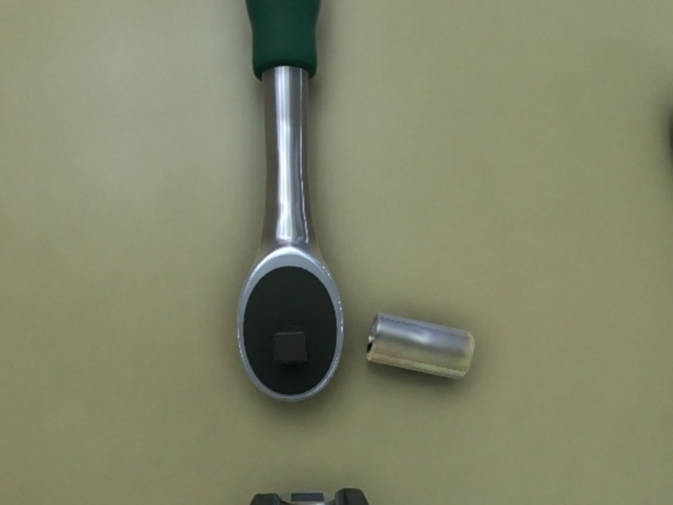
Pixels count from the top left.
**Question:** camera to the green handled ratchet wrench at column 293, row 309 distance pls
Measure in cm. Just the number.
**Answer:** 11.1

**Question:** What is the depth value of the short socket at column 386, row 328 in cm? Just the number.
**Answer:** 11.5

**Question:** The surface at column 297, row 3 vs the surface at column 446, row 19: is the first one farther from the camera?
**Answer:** No.

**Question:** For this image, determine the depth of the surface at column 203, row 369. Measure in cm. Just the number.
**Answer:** 12.1

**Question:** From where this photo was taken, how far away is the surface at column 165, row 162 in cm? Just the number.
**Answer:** 13.2

